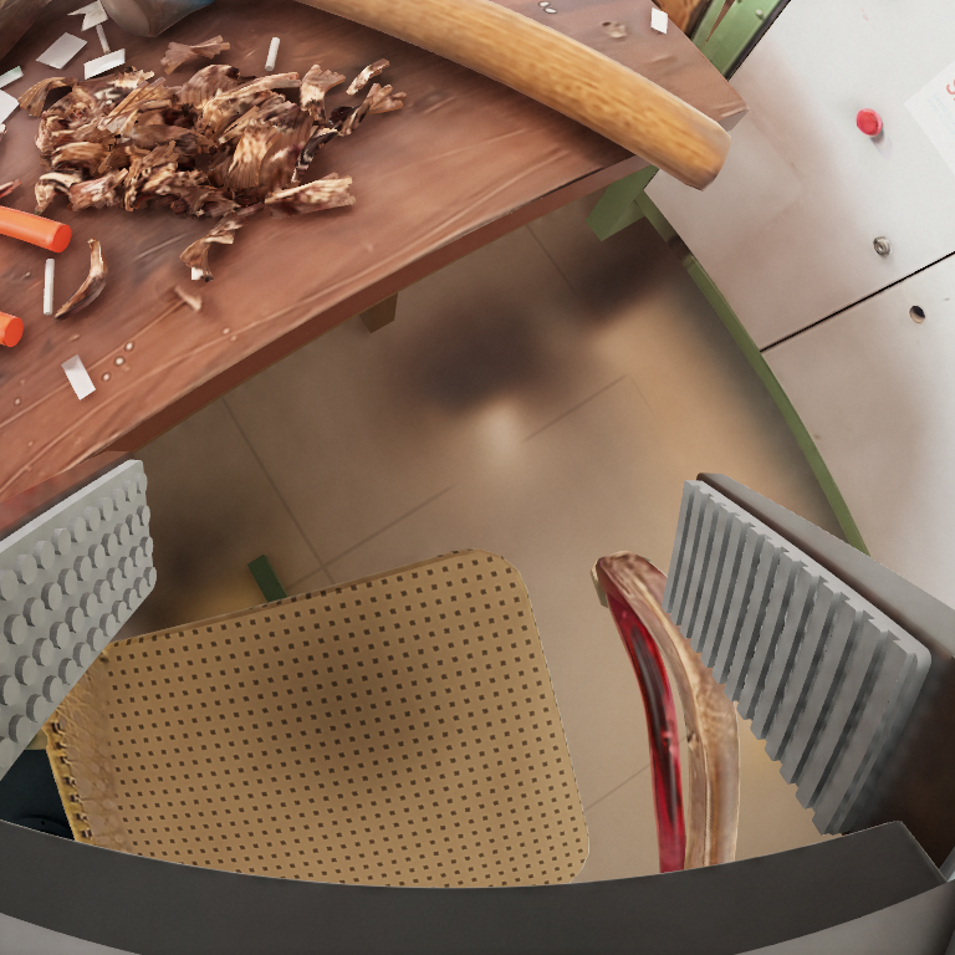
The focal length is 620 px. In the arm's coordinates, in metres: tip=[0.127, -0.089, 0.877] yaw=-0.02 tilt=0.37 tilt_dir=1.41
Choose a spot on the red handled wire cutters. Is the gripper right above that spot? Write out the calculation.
Red handled wire cutters: at (40, 231)
Where the gripper would land: (372, 529)
Error right in the image: about -0.137 m
Error up in the image: about 0.099 m
Image right, in the arm's axes = (cos(yaw), sin(yaw)) = (cos(-0.02), sin(-0.02)) = (1.000, -0.020)
Image up, in the arm's axes = (-sin(yaw), cos(yaw)) = (0.020, 1.000)
Move = error right * image right + error up * image up = -0.137 * (1.000, -0.020) + 0.099 * (0.020, 1.000) = (-0.135, 0.102) m
Target = tip + move = (0.127, -0.089) + (-0.135, 0.102) = (-0.008, 0.013) m
Distance to move = sqrt((-0.135)^2 + 0.102^2) = 0.169 m
Lined up (within 0.02 m)? 0.169 >= 0.02, so no
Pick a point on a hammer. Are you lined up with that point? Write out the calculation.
Hammer: at (591, 73)
Where the gripper would land: (372, 529)
Error right in the image: about 0.067 m
Error up in the image: about 0.168 m
Image right, in the arm's axes = (cos(yaw), sin(yaw)) = (cos(-0.02), sin(-0.02)) = (1.000, -0.020)
Image up, in the arm's axes = (-sin(yaw), cos(yaw)) = (0.020, 1.000)
Move = error right * image right + error up * image up = 0.067 * (1.000, -0.020) + 0.168 * (0.020, 1.000) = (0.070, 0.167) m
Target = tip + move = (0.127, -0.089) + (0.070, 0.167) = (0.197, 0.078) m
Distance to move = sqrt(0.070^2 + 0.167^2) = 0.181 m
Lined up (within 0.02 m)? 0.181 >= 0.02, so no
